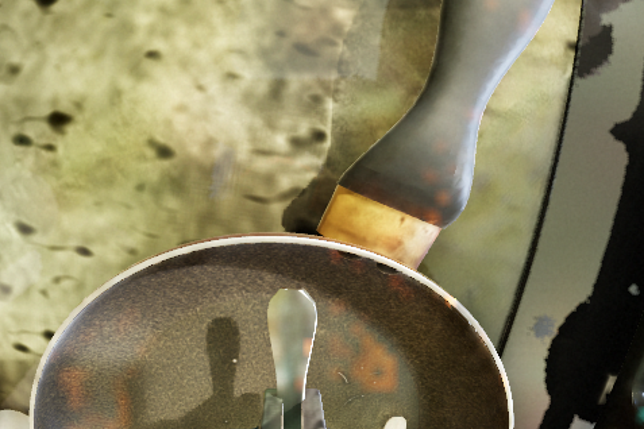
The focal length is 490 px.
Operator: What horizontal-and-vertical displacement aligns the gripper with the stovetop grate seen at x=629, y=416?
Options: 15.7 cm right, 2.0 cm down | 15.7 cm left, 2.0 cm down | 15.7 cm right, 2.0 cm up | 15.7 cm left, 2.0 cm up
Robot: 15.7 cm right, 2.0 cm down
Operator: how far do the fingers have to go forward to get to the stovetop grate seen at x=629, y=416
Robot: 1.1 cm
